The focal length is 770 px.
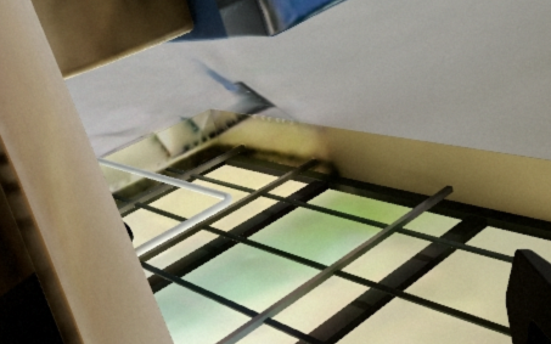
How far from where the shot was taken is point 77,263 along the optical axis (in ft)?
0.498

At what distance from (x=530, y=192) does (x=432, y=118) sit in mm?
296

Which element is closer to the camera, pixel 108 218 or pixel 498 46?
pixel 108 218

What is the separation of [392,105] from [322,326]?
644mm

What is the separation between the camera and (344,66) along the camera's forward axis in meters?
2.005

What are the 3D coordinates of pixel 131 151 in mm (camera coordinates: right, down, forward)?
(-332, -48, 1786)

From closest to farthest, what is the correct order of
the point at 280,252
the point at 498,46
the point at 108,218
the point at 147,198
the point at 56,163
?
the point at 56,163
the point at 108,218
the point at 280,252
the point at 147,198
the point at 498,46

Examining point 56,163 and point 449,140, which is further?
point 449,140

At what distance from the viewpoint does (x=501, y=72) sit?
5.520 feet

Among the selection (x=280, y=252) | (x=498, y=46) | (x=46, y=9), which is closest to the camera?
(x=46, y=9)

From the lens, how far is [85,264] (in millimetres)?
162

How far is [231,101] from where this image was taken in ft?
6.334

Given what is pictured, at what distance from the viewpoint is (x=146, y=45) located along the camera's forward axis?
0.555 m

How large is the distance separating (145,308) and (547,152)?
1.117 m

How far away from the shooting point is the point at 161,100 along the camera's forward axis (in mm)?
2089

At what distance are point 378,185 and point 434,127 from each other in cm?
17.3

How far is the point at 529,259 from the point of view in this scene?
0.468 feet

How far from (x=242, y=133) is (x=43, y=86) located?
1.646 m

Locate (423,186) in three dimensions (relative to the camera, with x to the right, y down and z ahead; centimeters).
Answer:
(28.4, 2.8, 146.6)

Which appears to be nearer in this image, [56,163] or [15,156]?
[15,156]

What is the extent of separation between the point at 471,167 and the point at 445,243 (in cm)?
18.7

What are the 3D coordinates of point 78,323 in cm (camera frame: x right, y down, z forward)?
(-3.2, 2.5, 12.5)

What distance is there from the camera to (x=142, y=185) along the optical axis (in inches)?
71.61
